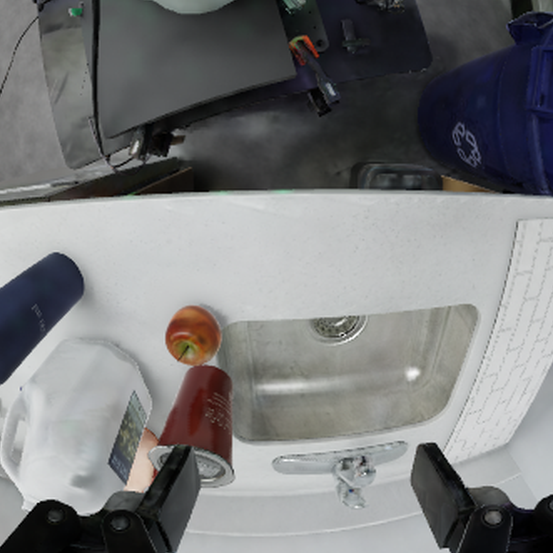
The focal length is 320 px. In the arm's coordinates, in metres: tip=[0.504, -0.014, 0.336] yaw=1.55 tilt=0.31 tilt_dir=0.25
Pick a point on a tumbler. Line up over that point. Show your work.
Tumbler: pixel (186, 418)
Spot straight below the gripper: (281, 241)
Error right in the image ≈ -0.111 m
Error up in the image ≈ -0.163 m
Image right, in the arm's axes = (cos(yaw), sin(yaw)) = (cos(1.55), sin(1.55)) = (0.021, 1.000)
Image up, in the arm's axes = (-sin(yaw), cos(yaw)) = (-1.000, 0.021)
Move = error right × image right + error up × image up = -0.111 × (0.021, 1.000) + (-0.163) × (-1.000, 0.021) = (0.161, -0.114) m
New position = tip + move = (0.504, -0.014) + (0.161, -0.114) = (0.665, -0.128) m
Distance to move = √(0.161² + (-0.114)²) = 0.197 m
Already lined up (within 0.02 m)? 0.197 ≥ 0.02, so no
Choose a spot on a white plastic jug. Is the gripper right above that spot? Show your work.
White plastic jug: pixel (102, 415)
Spot straight below the gripper: (281, 241)
Error right in the image ≈ -0.208 m
Error up in the image ≈ -0.158 m
Image right, in the arm's axes = (cos(yaw), sin(yaw)) = (cos(1.55), sin(1.55)) = (0.021, 1.000)
Image up, in the arm's axes = (-sin(yaw), cos(yaw)) = (-1.000, 0.021)
Move = error right × image right + error up × image up = -0.208 × (0.021, 1.000) + (-0.158) × (-1.000, 0.021) = (0.154, -0.211) m
New position = tip + move = (0.504, -0.014) + (0.154, -0.211) = (0.658, -0.225) m
Distance to move = √(0.154² + (-0.211)²) = 0.261 m
Lined up (within 0.02 m)? 0.261 ≥ 0.02, so no
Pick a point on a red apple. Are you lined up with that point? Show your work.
Red apple: pixel (196, 346)
Spot straight below the gripper: (281, 241)
Error right in the image ≈ -0.095 m
Error up in the image ≈ -0.098 m
Image right, in the arm's axes = (cos(yaw), sin(yaw)) = (cos(1.55), sin(1.55)) = (0.021, 1.000)
Image up, in the arm's axes = (-sin(yaw), cos(yaw)) = (-1.000, 0.021)
Move = error right × image right + error up × image up = -0.095 × (0.021, 1.000) + (-0.098) × (-1.000, 0.021) = (0.096, -0.097) m
New position = tip + move = (0.504, -0.014) + (0.096, -0.097) = (0.600, -0.111) m
Distance to move = √(0.096² + (-0.097)²) = 0.136 m
Lined up (within 0.02 m)? 0.136 ≥ 0.02, so no
